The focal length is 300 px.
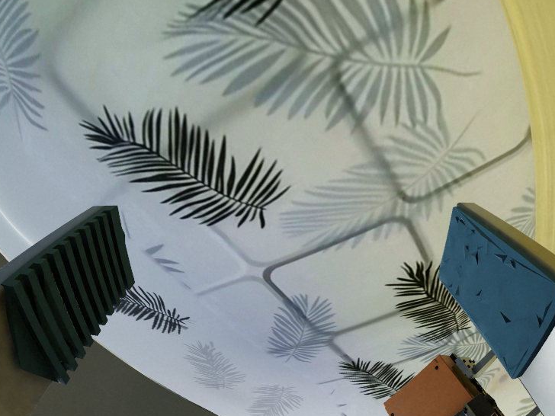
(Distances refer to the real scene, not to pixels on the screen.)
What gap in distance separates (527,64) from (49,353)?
0.369 meters

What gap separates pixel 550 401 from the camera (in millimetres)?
29

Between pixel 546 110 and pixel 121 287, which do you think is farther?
pixel 546 110

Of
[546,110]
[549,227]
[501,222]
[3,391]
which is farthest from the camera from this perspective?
[549,227]

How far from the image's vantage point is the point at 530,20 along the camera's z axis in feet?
0.522

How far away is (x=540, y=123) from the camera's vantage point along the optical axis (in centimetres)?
22.4

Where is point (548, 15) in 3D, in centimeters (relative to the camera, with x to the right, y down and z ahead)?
(21.3, -15.4, 13.3)

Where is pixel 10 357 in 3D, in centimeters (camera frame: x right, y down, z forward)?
(-4.6, 2.5, 3.3)

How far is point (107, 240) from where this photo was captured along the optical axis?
0.219 feet

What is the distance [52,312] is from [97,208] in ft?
0.109

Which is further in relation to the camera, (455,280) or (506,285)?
(455,280)

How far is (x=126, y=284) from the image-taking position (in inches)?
2.98

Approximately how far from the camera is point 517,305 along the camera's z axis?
4.2 centimetres

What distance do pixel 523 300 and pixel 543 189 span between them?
363mm

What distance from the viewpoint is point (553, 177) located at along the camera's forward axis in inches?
9.29

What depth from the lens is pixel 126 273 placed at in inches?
2.98

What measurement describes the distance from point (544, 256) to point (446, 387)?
276 millimetres

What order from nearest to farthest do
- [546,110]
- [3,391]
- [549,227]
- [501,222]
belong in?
[3,391] → [501,222] → [546,110] → [549,227]

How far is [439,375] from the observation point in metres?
0.240

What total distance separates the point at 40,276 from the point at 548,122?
1.218ft

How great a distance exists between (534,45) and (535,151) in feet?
0.446

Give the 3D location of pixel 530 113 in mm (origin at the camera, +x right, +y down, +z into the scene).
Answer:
(275, -105, 235)

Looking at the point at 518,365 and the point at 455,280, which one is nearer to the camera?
the point at 518,365
